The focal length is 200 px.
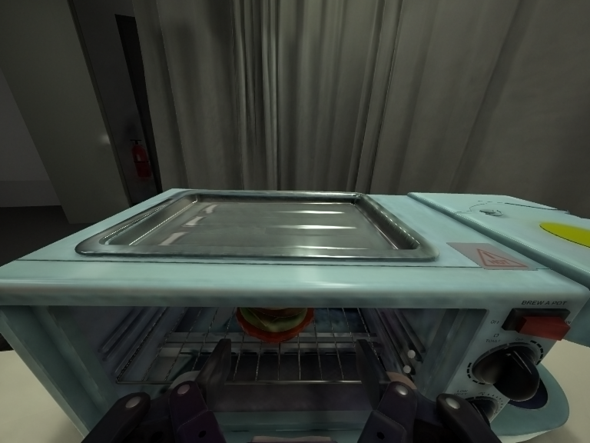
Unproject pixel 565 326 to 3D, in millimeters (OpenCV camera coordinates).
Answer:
(138, 54, 100)

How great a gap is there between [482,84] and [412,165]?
1.287 feet

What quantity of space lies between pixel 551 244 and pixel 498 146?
0.808m

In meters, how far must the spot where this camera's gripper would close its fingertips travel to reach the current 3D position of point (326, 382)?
0.049

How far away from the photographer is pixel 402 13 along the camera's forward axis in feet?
3.442

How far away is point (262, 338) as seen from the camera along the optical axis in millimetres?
175

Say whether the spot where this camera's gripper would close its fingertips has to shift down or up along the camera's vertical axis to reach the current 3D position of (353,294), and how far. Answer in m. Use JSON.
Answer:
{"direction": "up", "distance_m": 0.053}

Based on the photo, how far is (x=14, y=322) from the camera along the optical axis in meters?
0.103

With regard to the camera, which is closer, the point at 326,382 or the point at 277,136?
the point at 326,382

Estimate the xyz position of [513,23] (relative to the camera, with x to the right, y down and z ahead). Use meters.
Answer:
(0.723, -0.654, 0.648)

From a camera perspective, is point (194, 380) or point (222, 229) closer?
point (194, 380)

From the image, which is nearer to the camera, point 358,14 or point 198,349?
point 198,349

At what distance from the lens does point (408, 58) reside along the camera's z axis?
3.362 ft

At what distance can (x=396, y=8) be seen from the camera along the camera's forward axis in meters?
1.070

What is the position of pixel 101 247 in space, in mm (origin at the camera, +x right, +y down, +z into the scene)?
(-116, 15, 117)

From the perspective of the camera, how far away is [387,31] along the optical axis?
111.5 centimetres

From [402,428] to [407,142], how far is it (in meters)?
1.296

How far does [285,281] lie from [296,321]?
0.335 feet

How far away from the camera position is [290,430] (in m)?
0.168

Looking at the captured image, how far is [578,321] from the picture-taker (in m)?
0.137

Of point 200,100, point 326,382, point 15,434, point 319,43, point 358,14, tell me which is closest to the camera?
point 326,382

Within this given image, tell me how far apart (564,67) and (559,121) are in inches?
5.62

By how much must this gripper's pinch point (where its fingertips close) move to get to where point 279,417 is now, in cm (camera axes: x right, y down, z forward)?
(-1.2, 7.9, 2.2)

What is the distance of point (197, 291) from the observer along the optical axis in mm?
96

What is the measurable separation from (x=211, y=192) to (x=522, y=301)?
0.273 meters

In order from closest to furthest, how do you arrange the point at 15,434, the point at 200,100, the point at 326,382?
the point at 326,382 < the point at 15,434 < the point at 200,100

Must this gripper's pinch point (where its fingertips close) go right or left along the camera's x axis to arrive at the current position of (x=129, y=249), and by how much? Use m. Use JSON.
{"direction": "left", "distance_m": 0.097}
